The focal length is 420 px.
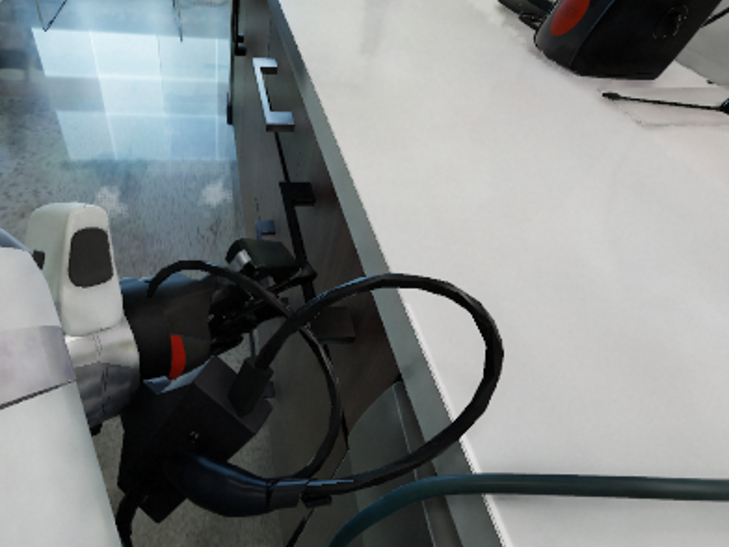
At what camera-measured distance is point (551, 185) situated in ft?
1.334

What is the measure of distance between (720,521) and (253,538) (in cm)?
89.1

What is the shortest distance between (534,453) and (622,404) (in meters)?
0.067

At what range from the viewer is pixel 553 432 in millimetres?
241

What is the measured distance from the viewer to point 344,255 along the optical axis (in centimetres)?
40.3

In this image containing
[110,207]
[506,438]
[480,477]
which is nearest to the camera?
[480,477]

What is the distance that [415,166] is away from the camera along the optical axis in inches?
14.86

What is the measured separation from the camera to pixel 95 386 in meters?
0.193

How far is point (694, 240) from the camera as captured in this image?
0.397 metres

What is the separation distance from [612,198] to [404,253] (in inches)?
8.67

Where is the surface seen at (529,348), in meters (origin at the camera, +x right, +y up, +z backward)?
(0.086, -0.042, -0.274)

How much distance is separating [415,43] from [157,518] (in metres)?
0.604

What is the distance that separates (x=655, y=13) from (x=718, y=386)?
47.6 cm

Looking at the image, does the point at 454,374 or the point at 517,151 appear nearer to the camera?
the point at 454,374

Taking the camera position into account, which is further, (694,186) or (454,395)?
(694,186)

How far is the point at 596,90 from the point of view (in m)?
0.589

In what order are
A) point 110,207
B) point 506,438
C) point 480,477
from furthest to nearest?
point 110,207 → point 506,438 → point 480,477

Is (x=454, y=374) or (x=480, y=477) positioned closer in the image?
(x=480, y=477)

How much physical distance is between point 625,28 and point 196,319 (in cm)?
60.7

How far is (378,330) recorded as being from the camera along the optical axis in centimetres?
33.6

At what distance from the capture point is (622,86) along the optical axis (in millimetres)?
617

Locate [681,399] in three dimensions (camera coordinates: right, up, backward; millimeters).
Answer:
(164, -67, -280)

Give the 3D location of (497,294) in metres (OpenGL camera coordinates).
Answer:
(0.076, -0.011, -0.297)
